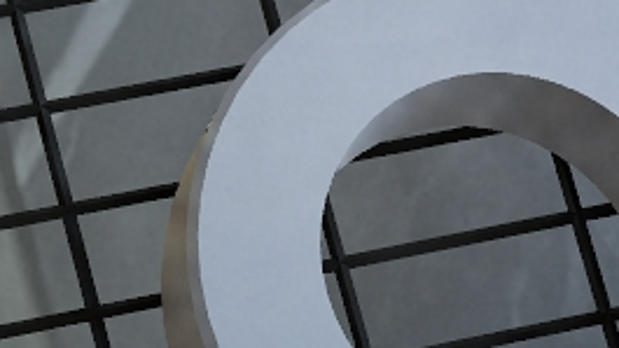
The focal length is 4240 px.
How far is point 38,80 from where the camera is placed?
429 mm

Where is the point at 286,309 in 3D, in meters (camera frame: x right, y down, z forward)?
(-0.002, 0.013, 0.407)

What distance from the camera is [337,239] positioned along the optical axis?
431mm

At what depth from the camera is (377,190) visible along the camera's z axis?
721 mm

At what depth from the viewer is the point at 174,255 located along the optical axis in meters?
0.41

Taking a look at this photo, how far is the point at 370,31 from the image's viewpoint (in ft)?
1.37

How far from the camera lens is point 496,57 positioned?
0.42 meters

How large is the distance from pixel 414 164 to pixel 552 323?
0.29 meters

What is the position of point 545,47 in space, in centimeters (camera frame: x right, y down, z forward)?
(2.4, -1.3, 42.2)

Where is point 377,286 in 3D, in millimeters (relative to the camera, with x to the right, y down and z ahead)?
(11, 19, 716)

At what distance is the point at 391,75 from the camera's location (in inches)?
16.44

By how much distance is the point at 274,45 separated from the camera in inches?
16.38

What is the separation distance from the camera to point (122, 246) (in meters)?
0.72
